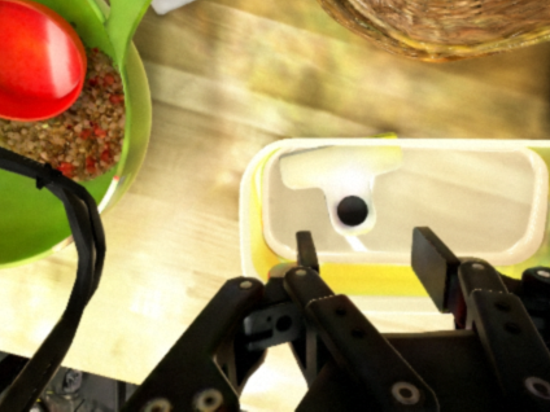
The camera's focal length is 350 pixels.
wrist frame vert delta from the gripper's centerline to the surface at x=212, y=92: up by 7.2 cm
the surface at x=27, y=3 side-to-side offset from the gripper axis: left by 18.5 cm
the surface at x=27, y=3 vert. offset from the tool axis, wrist cam: up by 12.3 cm
the surface at x=212, y=92 left or right of hand: left
